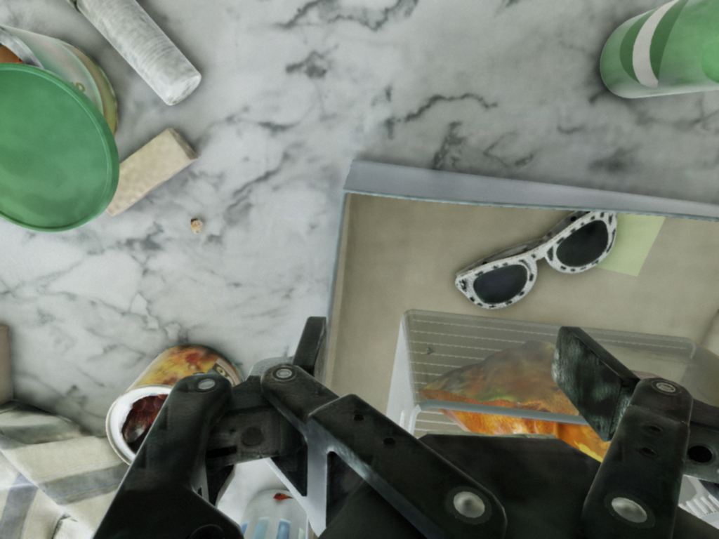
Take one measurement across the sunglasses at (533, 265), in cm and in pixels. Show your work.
Physical span: about 11.6 cm
Edges: (469, 298), (617, 222)
Span in the image = sqrt((617 - 469)^2 + (298 - 222)^2) = 166 px
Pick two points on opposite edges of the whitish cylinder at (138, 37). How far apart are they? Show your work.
Physical span: about 2.9 cm
Edges: (121, 55), (155, 22)
Span in the image = sqrt((155 - 121)^2 + (55 - 22)^2) = 47 px
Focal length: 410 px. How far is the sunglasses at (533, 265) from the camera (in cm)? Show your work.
Depth = focal length * physical span / span in the image = 410 * 11.6 / 166 = 28.7 cm
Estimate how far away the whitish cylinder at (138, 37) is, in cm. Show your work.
Depth = focal length * physical span / span in the image = 410 * 2.9 / 47 = 25.3 cm
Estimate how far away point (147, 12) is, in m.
0.27
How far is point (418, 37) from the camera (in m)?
0.27
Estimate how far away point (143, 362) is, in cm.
35.8
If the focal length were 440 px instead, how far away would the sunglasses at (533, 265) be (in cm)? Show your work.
Depth = focal length * physical span / span in the image = 440 * 11.6 / 166 = 30.7 cm
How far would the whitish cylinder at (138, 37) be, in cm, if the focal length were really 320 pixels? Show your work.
Depth = focal length * physical span / span in the image = 320 * 2.9 / 47 = 19.7 cm
